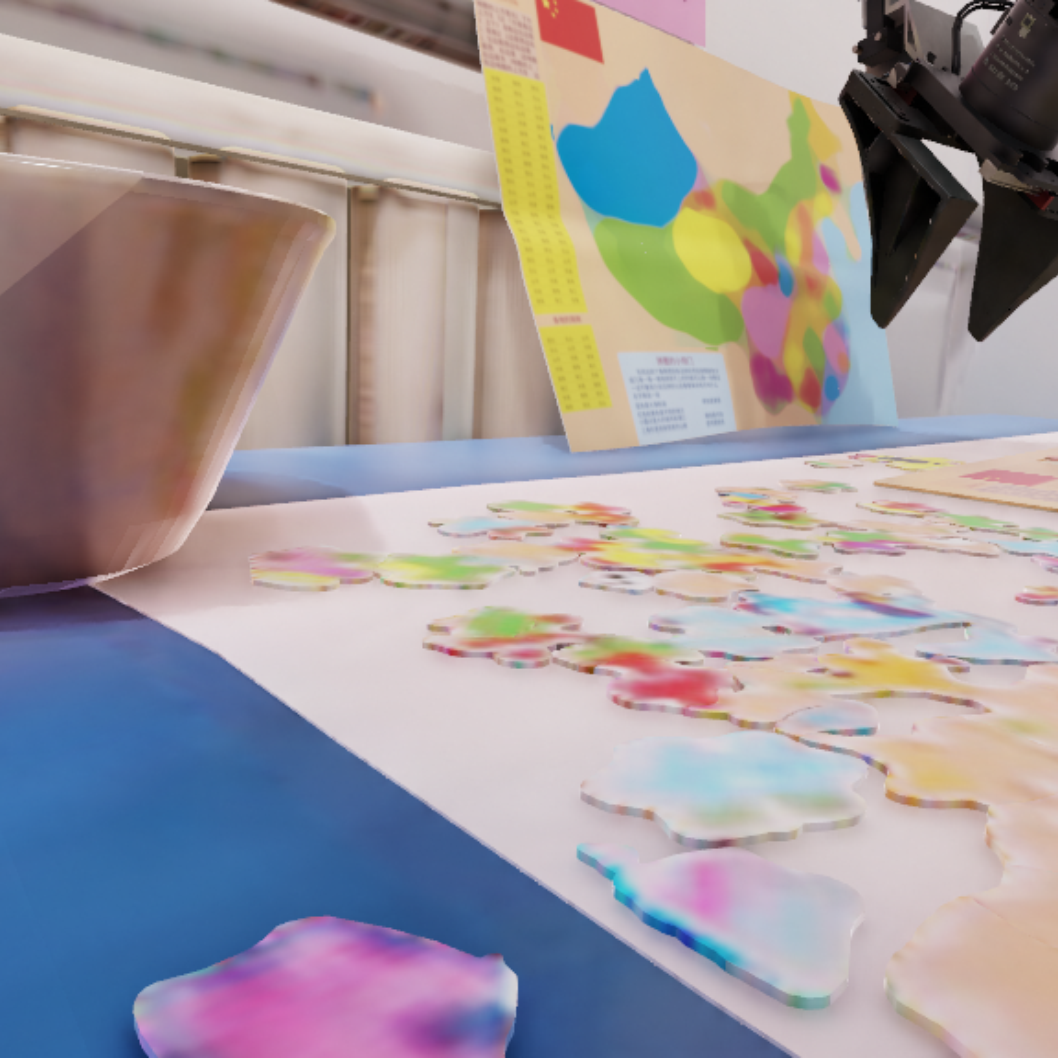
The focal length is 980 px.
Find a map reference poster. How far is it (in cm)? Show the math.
Pixel: (735, 254)
Endpoints: (657, 29), (718, 433)
Span in pixels = sqrt((718 - 657)^2 + (433 - 29)^2) = 409 px
Physical span: about 25.7 cm
Distance from the camera = focal length * physical span / span in pixels = 980 * 25.7 / 409 = 61.6 cm
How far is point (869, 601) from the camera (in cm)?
22.6
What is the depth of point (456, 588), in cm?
21.8
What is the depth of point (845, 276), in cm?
75.9
